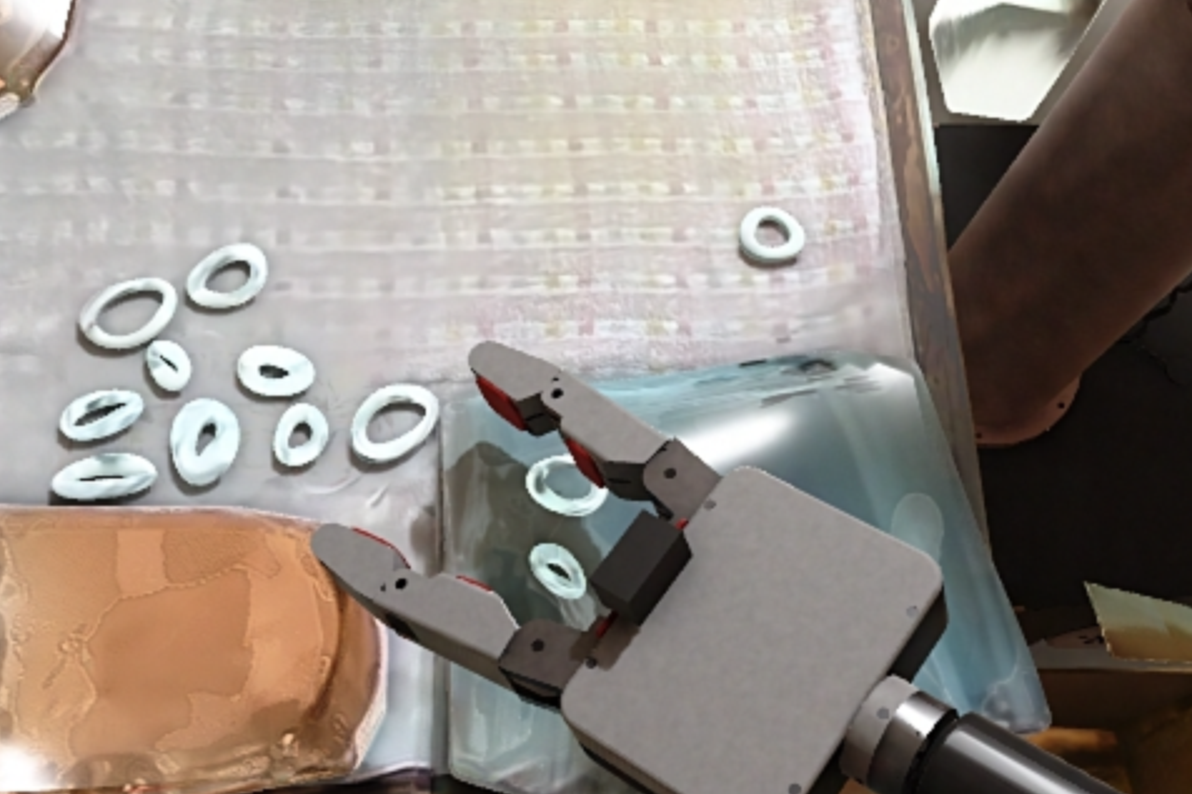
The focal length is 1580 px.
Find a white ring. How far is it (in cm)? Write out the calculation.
Position in the image: (301, 364)
Opposite edges: (238, 370), (313, 370)
Size in pixels = 313 - 238 = 75 px
Real size ~ 4.0 cm
Depth = focal length * real size / size in pixels = 1580 * 4.0 / 75 = 84.3 cm
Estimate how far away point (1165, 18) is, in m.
0.953
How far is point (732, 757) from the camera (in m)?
0.640
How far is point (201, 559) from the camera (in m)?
0.813
